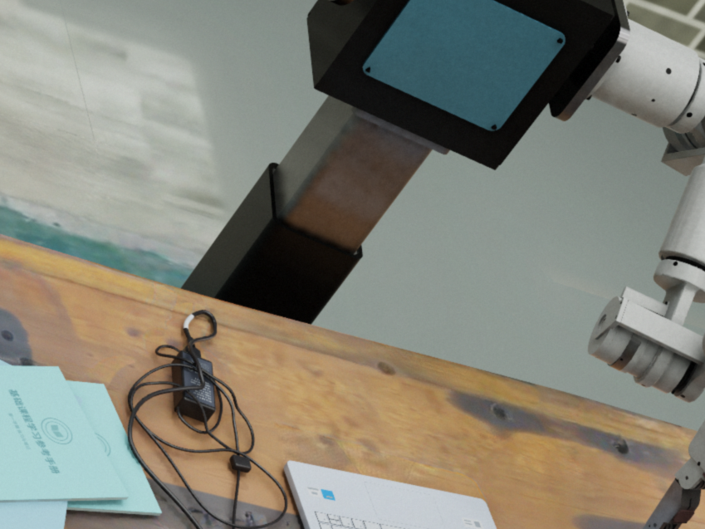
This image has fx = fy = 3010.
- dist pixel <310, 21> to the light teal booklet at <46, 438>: 0.75 m.
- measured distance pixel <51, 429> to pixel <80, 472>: 0.07 m.
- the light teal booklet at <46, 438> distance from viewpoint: 3.55 m.
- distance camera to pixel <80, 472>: 3.54 m.
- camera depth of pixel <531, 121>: 3.94 m.
